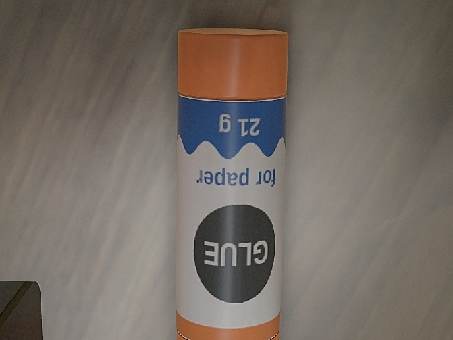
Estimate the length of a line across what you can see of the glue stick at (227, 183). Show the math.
Actual size ≈ 2.7 cm
Opposite edges: (176, 183), (284, 185)
Size in the image = √((284 - 176)² + (185 - 183)²) = 108 px
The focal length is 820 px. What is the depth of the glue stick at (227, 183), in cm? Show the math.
Distance from the camera = focal length × actual size / size in the image = 820 × 2.7 / 108 = 20.5 cm
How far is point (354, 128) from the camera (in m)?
0.226
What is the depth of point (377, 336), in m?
0.238
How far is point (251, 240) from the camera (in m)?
0.205
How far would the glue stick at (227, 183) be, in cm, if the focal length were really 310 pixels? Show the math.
Distance from the camera = focal length × actual size / size in the image = 310 × 2.7 / 108 = 7.8 cm
